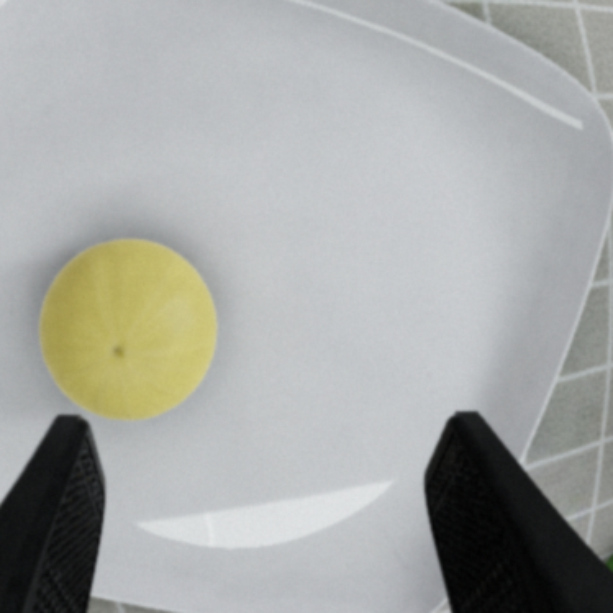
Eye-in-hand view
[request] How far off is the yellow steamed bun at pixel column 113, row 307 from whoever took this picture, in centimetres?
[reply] approximately 13.3 cm
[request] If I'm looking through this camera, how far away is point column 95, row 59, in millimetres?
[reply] approximately 151 mm
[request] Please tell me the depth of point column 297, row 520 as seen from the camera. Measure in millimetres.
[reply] approximately 199 mm
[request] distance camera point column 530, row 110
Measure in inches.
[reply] approximately 6.8 in
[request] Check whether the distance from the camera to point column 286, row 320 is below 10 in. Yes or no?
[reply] yes
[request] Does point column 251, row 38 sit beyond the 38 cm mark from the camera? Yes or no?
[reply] no
